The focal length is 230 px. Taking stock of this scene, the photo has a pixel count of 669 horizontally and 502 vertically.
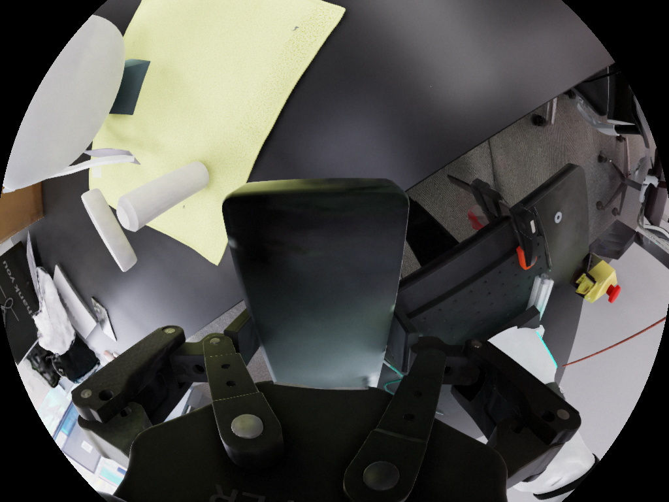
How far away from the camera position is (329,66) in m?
0.191

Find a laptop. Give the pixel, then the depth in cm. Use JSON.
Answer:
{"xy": [84, 325], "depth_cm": 41.6}

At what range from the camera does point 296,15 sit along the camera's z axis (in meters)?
0.157

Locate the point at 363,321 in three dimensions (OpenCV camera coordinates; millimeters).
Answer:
(14, 34, 106)

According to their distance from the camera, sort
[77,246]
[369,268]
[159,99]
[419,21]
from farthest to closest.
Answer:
[77,246]
[159,99]
[419,21]
[369,268]

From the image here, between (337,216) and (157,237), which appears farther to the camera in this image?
(157,237)

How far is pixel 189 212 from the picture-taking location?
26.7cm

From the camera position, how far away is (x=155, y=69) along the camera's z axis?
0.170 metres

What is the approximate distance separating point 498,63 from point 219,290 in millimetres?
506

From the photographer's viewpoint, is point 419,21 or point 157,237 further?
point 157,237

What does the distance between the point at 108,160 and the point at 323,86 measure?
0.873 feet

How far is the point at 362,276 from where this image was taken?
3.69 inches

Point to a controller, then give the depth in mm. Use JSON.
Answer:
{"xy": [158, 200], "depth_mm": 169}

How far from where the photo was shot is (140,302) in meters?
0.356

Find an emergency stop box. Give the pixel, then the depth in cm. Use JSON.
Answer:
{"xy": [586, 276], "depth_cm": 24.4}

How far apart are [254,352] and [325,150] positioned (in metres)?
0.208

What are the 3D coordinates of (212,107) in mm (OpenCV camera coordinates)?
(-139, -163, 205)

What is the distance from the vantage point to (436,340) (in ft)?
0.301

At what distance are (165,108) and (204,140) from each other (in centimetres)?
8.0

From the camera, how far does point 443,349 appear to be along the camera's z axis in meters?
0.082
